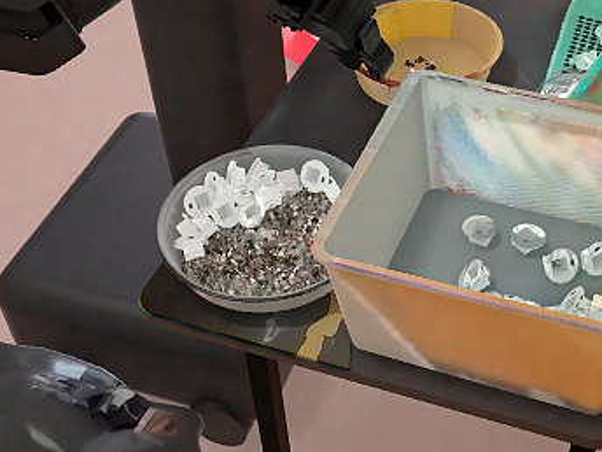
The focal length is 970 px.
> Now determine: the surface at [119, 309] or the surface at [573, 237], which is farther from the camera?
surface at [119, 309]
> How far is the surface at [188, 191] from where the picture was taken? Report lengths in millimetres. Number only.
1073
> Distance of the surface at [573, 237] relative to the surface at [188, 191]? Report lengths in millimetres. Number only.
423
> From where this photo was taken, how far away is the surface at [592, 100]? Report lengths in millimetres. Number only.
1038
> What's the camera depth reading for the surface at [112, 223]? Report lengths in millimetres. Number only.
1568
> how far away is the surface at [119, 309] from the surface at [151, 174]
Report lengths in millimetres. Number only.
287
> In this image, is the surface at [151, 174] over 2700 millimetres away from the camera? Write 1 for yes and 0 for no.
0
